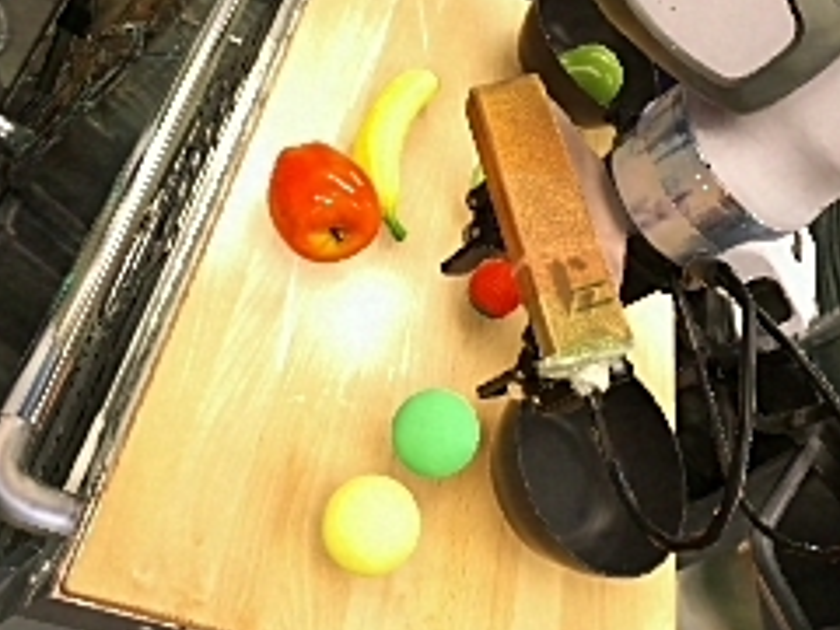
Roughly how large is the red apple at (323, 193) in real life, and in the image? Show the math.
Physical span ≈ 8.1 cm
Opposite edges: (323, 143), (323, 261)
Span in the image = 261 - 143 = 118 px
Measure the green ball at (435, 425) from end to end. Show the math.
Physical span ≈ 5.7 cm
Opposite edges: (435, 388), (435, 476)
Span in the image = 476 - 388 = 88 px
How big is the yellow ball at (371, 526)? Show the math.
Physical span ≈ 5.7 cm
Opposite edges: (371, 476), (371, 576)
Span in the image = 576 - 476 = 100 px
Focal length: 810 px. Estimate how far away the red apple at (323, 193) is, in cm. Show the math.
Depth = focal length × physical span / span in the image = 810 × 8.1 / 118 = 55.6 cm
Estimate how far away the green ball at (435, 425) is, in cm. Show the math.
Depth = focal length × physical span / span in the image = 810 × 5.7 / 88 = 52.5 cm
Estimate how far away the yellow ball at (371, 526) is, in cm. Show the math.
Depth = focal length × physical span / span in the image = 810 × 5.7 / 100 = 46.2 cm
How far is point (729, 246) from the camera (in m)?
0.363
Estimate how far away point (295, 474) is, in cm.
51.3
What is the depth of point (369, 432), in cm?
55.8
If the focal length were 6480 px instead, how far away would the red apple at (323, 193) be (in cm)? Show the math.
Depth = focal length × physical span / span in the image = 6480 × 8.1 / 118 = 444.8 cm
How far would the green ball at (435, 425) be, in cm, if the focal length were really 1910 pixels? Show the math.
Depth = focal length × physical span / span in the image = 1910 × 5.7 / 88 = 123.7 cm
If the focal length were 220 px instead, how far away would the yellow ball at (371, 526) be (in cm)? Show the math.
Depth = focal length × physical span / span in the image = 220 × 5.7 / 100 = 12.5 cm
